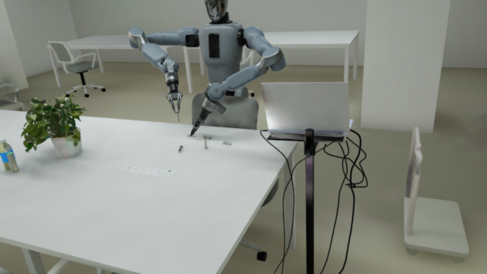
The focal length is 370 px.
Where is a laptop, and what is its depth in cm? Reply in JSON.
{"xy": [330, 102], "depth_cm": 153.8}
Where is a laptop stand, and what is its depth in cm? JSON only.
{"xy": [309, 245], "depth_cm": 175.9}
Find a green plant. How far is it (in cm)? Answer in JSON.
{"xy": [68, 141], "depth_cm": 192.9}
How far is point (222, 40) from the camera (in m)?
2.235
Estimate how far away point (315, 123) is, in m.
1.620
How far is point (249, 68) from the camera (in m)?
1.945
